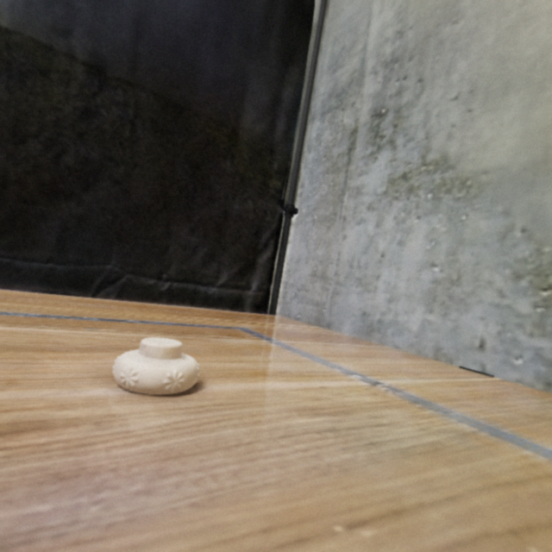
Find the difference in distance from the camera, the surface at column 261, row 221 versus the surface at column 7, row 95. (in m) Leave out the unit. Answer: 0.273
what depth is the surface at column 323, row 453 at
(in m) Leave out the unit. Answer: 0.158
The surface at column 197, row 49 closer than 0.6 m to the lens? Answer: No.
How far is the surface at column 323, row 453 from the surface at column 94, row 526? (in m) Leave out the unit. Answer: 0.096
the camera and the surface at column 94, row 526 less than 0.17 m apart? Answer: Yes.
Is the camera closer to the surface at column 502, row 109 than to the surface at column 204, row 1? Answer: Yes.
